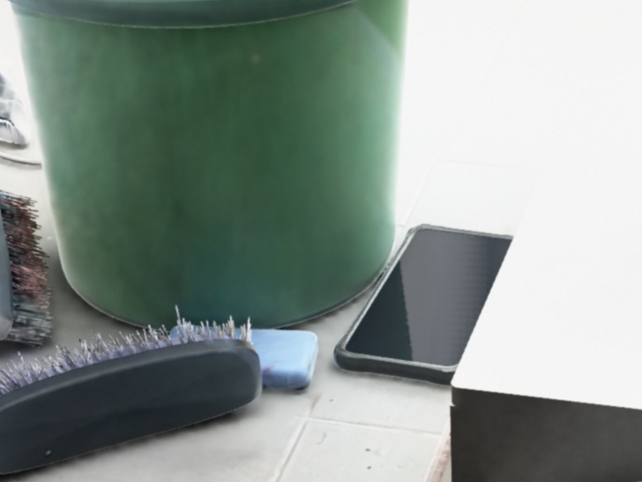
Given 2 m, is the dark grey scrub brush at pixel x=170, y=395 nearer the camera than that? (yes/no) Answer: Yes
At what distance from the camera does the surface at x=124, y=67 appear? Report lengths in meters. Round it. Leave out the unit. Answer: 1.6
Range to the surface at x=143, y=205? Report lengths in meters. Round it. Leave out the unit. Answer: 1.7
Depth to the surface at x=303, y=26, please. Report lengths in meters. Round it. Leave out the unit. Answer: 1.6
